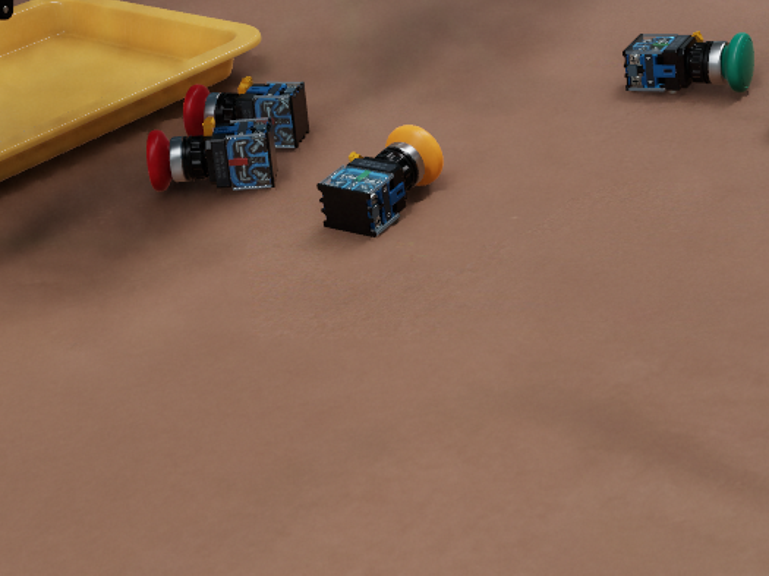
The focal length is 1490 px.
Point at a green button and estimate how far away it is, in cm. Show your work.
Pixel: (656, 71)
Endpoints: (625, 60), (754, 62)
Apparent size = √((754 - 625)² + (62 - 60)²) = 129 px
Real size ≈ 8.2 cm
Distance from the camera = focal length × real size / apparent size = 1490 × 8.2 / 129 = 94.7 cm
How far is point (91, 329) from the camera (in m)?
0.79
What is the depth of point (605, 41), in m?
1.09
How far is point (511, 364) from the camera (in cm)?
70.9
